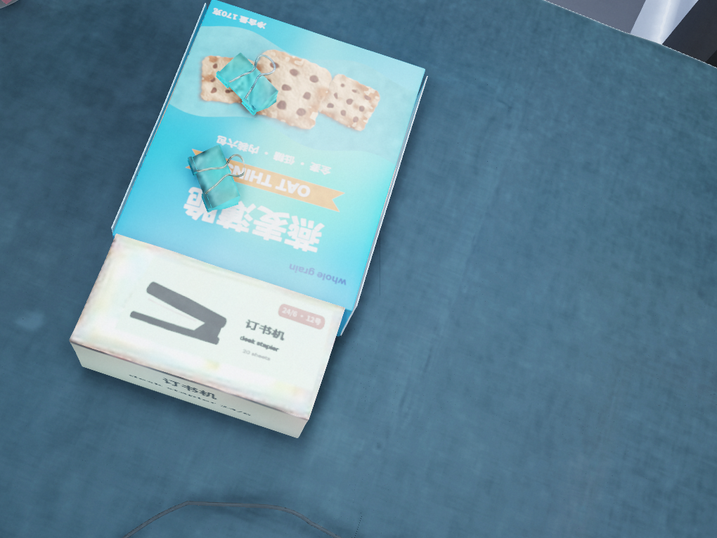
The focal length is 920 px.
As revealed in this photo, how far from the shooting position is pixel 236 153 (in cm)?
51.4

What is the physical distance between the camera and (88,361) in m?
0.494

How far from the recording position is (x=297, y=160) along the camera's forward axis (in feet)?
1.699

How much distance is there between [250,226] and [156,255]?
0.053 meters

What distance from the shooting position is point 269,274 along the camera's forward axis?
49.3 centimetres

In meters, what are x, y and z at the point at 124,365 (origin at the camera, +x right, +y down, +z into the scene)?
(-0.120, 0.049, 0.474)

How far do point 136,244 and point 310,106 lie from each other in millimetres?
129

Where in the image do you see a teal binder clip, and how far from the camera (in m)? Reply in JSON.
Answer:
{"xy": [214, 168], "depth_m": 0.497}

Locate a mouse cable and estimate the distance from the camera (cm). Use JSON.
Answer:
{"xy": [145, 523], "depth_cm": 48.8}

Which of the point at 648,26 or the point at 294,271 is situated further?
the point at 648,26

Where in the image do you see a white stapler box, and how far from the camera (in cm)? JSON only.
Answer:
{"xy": [246, 325], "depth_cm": 47.6}

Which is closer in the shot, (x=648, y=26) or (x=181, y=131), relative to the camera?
(x=181, y=131)

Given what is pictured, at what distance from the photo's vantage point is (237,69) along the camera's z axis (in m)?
0.522

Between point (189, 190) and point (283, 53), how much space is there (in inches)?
4.09

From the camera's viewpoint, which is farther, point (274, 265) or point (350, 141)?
point (350, 141)

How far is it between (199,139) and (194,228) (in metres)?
0.054

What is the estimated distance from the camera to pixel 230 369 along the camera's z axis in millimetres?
467

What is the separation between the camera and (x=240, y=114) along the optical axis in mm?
523

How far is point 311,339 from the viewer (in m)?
0.479

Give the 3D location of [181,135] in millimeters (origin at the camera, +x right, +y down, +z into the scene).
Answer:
(-99, -74, 514)
